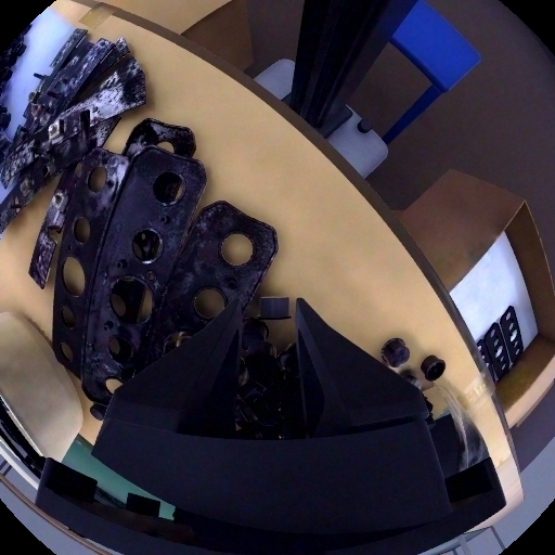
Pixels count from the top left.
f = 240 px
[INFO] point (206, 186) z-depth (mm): 136
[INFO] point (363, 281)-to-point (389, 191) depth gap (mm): 687
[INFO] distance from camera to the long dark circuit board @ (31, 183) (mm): 114
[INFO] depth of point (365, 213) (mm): 141
